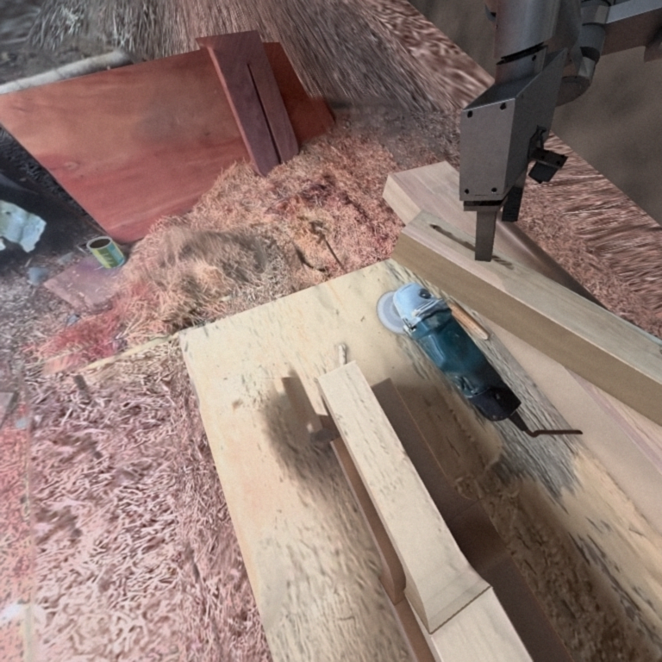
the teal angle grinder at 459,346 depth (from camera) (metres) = 0.400
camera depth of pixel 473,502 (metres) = 0.310
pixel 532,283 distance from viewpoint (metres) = 0.393
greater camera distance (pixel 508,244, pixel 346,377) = pixel 508,244
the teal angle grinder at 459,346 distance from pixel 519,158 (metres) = 0.245
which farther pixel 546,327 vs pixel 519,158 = pixel 546,327
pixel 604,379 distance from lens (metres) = 0.377
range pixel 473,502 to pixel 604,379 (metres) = 0.277
